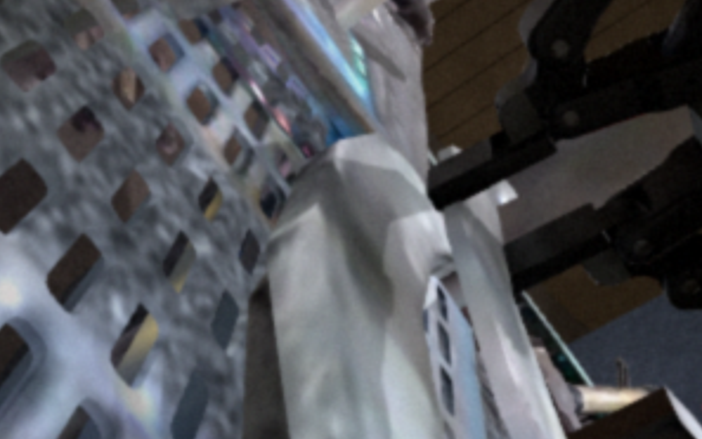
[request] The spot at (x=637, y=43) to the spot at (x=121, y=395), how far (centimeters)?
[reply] Around 16.7 centimeters, point to point.
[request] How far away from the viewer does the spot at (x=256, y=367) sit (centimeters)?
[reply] Roughly 19.2 centimeters from the viewpoint.
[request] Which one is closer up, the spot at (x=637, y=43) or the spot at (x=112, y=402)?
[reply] The closer one is the spot at (x=112, y=402).
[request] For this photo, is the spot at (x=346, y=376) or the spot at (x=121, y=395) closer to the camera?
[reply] Closer: the spot at (x=121, y=395)
